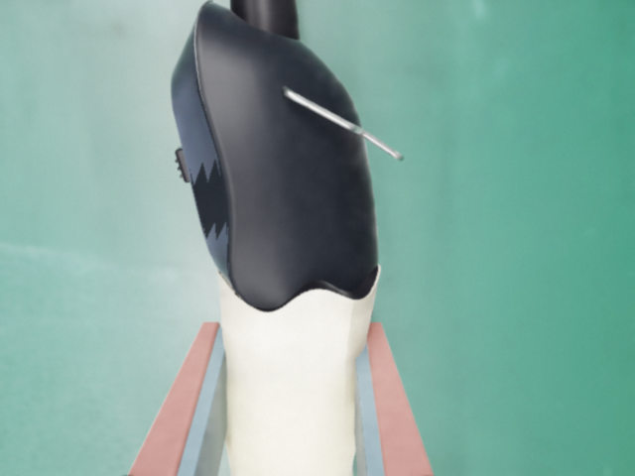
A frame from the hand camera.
Between pixel x=2, y=51 and pixel x=532, y=464, the greater distance from the camera belongs to pixel x=532, y=464.
Pixel x=272, y=165 has a depth from the camera of 136 millimetres.
Given pixel x=372, y=8 and pixel x=604, y=309, the farther one from the lens is pixel x=604, y=309.
Pixel x=532, y=464 and pixel x=432, y=172 are 109 millimetres apart.
In this image, the depth of pixel x=452, y=441 is roughly 233 millimetres.
The camera is separated from pixel x=432, y=172 by 209 millimetres.
